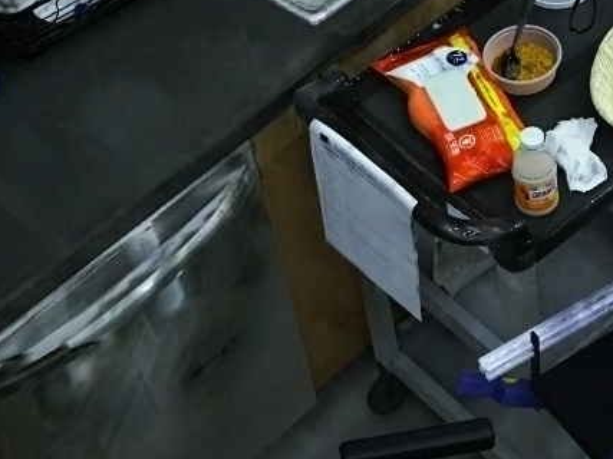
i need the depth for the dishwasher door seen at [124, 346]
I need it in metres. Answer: 3.22 meters
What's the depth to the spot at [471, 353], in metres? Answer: 3.69 meters
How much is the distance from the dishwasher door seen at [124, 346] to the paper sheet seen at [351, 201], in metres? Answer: 0.43 meters
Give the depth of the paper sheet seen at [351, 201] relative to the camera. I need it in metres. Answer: 3.07 meters
